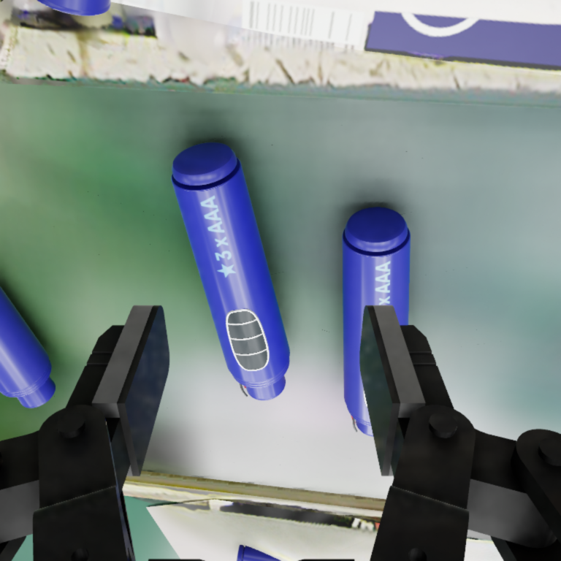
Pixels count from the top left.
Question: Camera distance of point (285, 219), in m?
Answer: I'd estimate 0.284 m.

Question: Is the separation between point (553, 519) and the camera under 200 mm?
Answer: Yep

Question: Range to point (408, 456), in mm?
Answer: The depth is 96 mm.

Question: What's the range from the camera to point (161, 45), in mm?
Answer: That's 213 mm.

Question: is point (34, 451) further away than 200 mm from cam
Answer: Nope

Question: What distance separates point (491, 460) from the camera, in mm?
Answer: That's 101 mm.

